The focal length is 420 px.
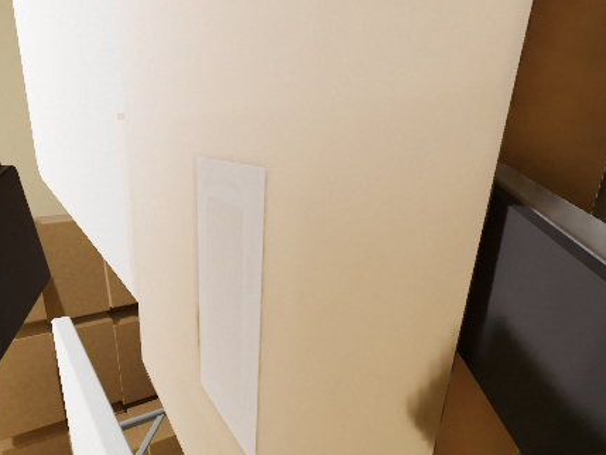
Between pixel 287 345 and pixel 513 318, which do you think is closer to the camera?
pixel 513 318

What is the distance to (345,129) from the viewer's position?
81mm

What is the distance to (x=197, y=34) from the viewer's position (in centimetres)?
14.0

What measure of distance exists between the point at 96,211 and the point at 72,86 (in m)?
0.14

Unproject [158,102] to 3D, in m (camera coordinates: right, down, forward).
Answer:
(-0.066, -0.055, 0.187)

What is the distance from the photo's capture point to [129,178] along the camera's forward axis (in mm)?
266

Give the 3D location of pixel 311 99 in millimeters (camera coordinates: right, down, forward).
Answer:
(1, -25, 89)

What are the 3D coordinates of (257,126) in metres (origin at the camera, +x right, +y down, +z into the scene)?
(-0.013, -0.025, 0.109)

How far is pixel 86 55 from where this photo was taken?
373mm

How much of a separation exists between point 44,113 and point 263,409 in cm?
68.4

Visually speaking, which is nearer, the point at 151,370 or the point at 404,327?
the point at 404,327

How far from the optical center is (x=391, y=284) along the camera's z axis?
0.07 metres

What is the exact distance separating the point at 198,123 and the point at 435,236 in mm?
105

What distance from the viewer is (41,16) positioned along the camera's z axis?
0.52 metres

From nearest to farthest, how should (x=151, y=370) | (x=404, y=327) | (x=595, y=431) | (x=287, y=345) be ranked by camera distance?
(x=595, y=431)
(x=404, y=327)
(x=287, y=345)
(x=151, y=370)

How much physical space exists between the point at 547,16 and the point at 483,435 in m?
0.08

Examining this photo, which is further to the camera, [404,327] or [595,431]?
[404,327]

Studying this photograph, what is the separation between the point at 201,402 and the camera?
17.2cm

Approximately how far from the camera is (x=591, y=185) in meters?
0.08

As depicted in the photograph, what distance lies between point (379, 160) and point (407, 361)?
33mm

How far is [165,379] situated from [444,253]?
0.696ft

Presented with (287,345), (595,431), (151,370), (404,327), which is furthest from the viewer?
(151,370)

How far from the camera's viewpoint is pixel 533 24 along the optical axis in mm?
86
